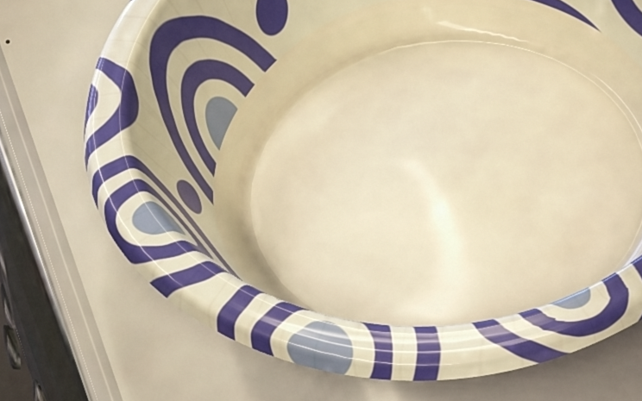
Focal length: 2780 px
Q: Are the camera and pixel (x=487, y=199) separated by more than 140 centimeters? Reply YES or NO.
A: NO.
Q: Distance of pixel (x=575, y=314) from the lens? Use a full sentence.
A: By my estimate, pixel (x=575, y=314) is 54.9 centimeters from the camera.
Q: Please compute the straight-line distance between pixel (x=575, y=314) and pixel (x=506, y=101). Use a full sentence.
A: The distance of pixel (x=575, y=314) from pixel (x=506, y=101) is about 9.7 centimeters.
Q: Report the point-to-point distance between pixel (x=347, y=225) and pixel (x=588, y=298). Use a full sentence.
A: A straight line from pixel (x=347, y=225) to pixel (x=588, y=298) would be 8.2 centimeters long.
